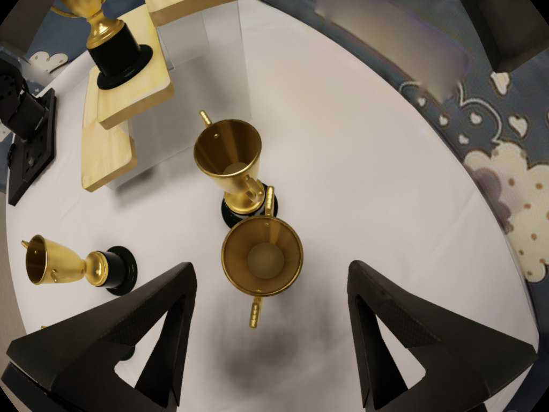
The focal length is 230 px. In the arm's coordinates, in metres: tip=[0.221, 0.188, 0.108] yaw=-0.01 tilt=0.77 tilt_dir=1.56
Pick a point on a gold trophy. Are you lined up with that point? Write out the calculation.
Gold trophy: at (260, 268)
Where the gripper would land if lowered vertically: (272, 273)
Error right in the picture ≈ -0.006 m
Error up in the picture ≈ 0.003 m
Picture right, in the arm's axes = (cos(yaw), sin(yaw)) = (cos(-0.01), sin(-0.01)) = (1.000, -0.010)
Picture up, in the arm's axes = (-sin(yaw), cos(yaw)) = (0.010, 1.000)
Move = error right × picture right + error up × picture up = -0.006 × (1.000, -0.010) + 0.003 × (0.010, 1.000) = (-0.006, 0.003) m
New position = tip + move = (0.221, 0.188) + (-0.006, 0.003) = (0.215, 0.191) m
Distance to move = √((-0.006)² + 0.003²) = 0.007 m
Lined up (within 0.02 m)? 0.007 < 0.02, so yes
